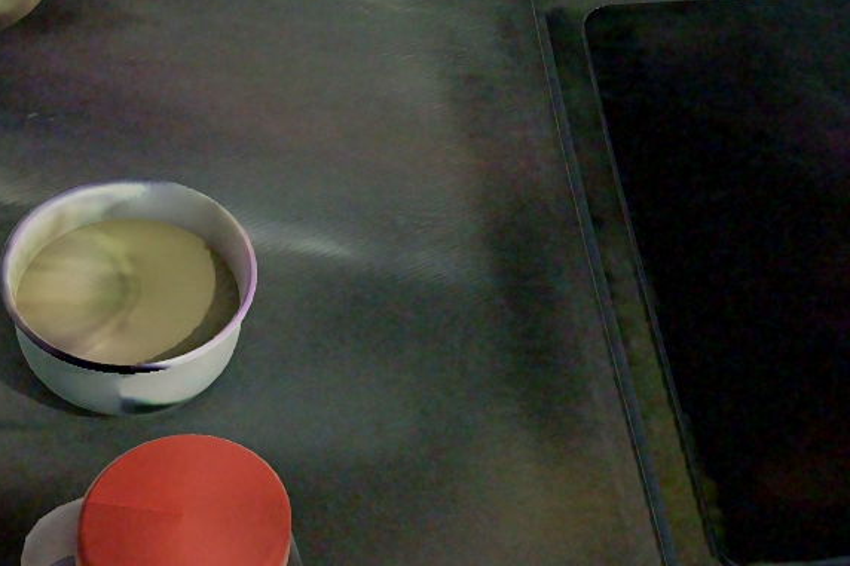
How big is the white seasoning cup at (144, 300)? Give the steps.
Actual size ≈ 11.3 cm
Opposite edges: (3, 249), (239, 335)
Size in the image = sqrt((239 - 3)^2 + (335 - 249)^2) = 251 px
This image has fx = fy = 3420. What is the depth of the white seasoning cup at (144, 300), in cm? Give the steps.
Distance = focal length * actual size / size in the image = 3420 * 11.3 / 251 = 154.0 cm
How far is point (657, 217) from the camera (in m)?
1.62
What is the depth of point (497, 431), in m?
1.55
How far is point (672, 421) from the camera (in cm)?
154.3
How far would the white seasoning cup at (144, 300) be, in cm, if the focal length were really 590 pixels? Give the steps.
Distance = focal length * actual size / size in the image = 590 * 11.3 / 251 = 26.6 cm
